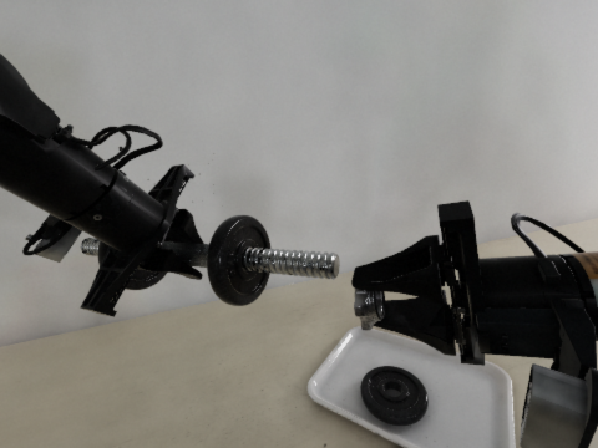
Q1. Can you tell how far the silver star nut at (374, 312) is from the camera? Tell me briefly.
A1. Estimated at 22.7 centimetres.

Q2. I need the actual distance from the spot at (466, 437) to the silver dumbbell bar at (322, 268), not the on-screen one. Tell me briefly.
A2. About 30.8 centimetres apart.

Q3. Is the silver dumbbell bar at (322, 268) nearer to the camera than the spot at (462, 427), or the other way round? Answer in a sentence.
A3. The closer one is the silver dumbbell bar at (322, 268).

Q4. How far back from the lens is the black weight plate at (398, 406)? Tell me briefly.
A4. About 36.9 centimetres.

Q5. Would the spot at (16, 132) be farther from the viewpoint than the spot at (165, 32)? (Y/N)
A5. N

